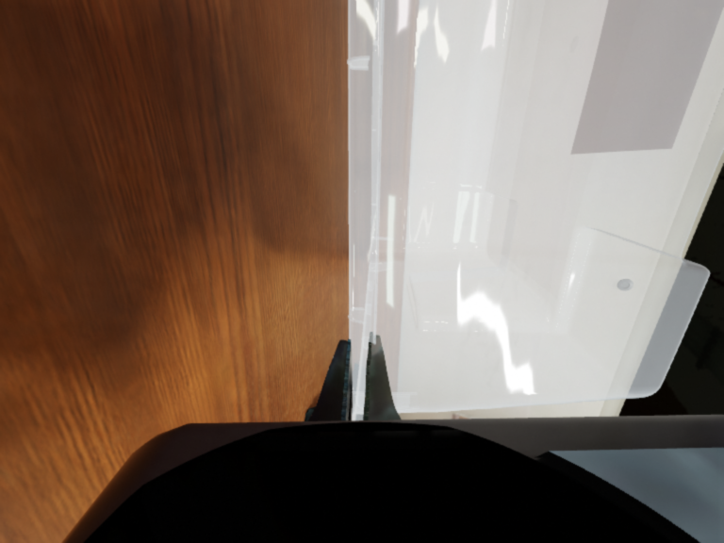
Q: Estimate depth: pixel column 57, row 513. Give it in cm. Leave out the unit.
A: 11.6
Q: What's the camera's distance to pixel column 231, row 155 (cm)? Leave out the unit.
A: 16.7
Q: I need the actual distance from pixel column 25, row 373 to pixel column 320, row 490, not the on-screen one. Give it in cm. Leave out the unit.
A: 14.1
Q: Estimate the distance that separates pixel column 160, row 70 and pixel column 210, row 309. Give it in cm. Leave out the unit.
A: 11.3
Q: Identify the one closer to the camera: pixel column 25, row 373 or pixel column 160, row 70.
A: pixel column 25, row 373
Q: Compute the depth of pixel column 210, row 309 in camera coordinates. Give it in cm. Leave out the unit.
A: 16.9
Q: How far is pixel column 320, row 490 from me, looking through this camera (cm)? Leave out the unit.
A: 1.7
